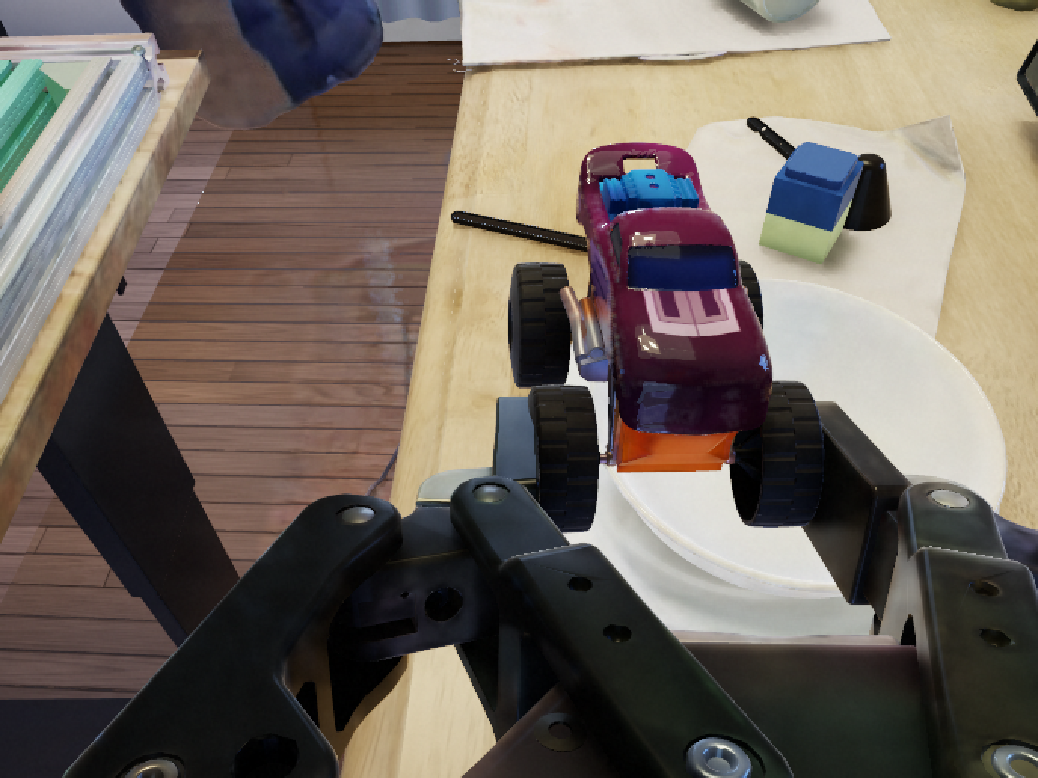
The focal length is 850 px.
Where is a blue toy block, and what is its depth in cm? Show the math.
Location: (827, 174)
Edge pixels: (803, 222), (826, 146)
Apparent span = √((826 − 803)² + (222 − 146)²) = 79 px
True span ≈ 3.7 cm
Depth = focal length × true span ÷ apparent span = 850 × 3.7 ÷ 79 = 39.8 cm
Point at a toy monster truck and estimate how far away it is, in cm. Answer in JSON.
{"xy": [691, 374], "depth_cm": 13.5}
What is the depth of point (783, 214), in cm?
40.4
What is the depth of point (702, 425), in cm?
13.8
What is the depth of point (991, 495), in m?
0.27
